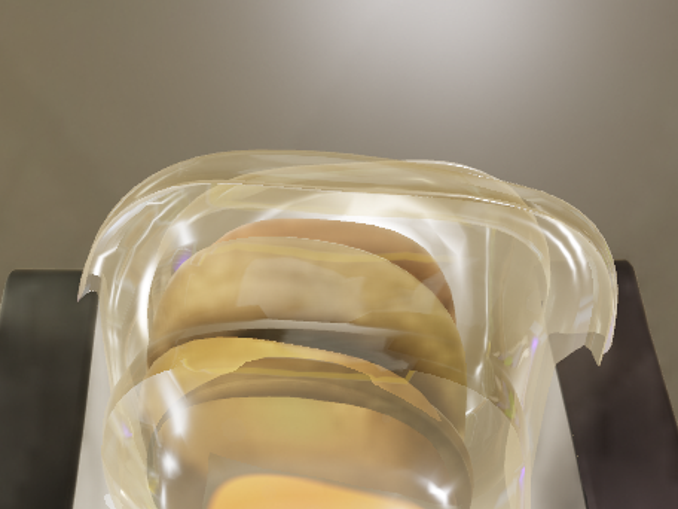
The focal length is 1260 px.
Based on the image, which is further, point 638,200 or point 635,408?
point 638,200

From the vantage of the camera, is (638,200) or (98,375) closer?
(98,375)

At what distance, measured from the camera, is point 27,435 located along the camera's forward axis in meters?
0.082

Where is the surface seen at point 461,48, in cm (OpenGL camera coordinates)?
(1.5, 2.6, -15.8)

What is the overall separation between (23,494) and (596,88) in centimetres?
10.5

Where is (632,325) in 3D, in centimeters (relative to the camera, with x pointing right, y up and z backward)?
(2.1, -0.5, -9.1)

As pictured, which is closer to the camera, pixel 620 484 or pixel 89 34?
pixel 620 484

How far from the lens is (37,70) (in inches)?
6.26

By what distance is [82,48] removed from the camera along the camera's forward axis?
0.157 metres

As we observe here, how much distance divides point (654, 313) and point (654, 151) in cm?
2.8

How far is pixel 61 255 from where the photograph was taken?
0.176 meters

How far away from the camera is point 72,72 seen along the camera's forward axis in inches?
6.27

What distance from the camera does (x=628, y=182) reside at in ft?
0.560

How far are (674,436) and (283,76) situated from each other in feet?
0.292

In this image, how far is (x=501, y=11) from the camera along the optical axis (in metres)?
0.156

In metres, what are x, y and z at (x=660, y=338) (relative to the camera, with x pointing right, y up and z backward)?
(0.047, -0.012, -0.187)

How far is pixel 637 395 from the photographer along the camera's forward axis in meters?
0.086

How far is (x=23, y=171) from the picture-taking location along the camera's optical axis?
0.551ft

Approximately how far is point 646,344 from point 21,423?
0.142ft
